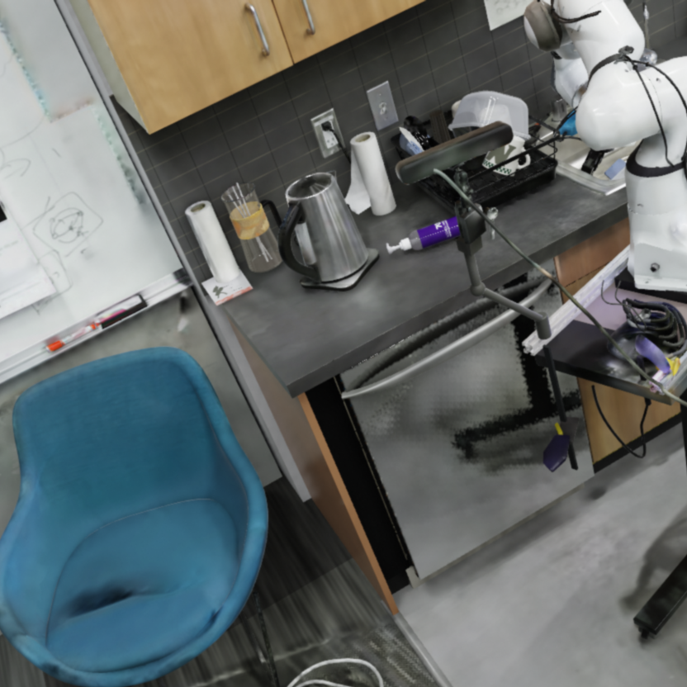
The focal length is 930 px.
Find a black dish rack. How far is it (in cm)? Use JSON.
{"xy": [555, 138], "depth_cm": 221.6}
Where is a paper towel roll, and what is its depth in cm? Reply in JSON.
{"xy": [359, 195], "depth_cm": 243.1}
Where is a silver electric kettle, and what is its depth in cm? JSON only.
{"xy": [309, 195], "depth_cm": 212.1}
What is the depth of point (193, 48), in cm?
188.8
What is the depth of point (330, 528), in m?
2.890
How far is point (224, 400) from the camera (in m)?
2.893
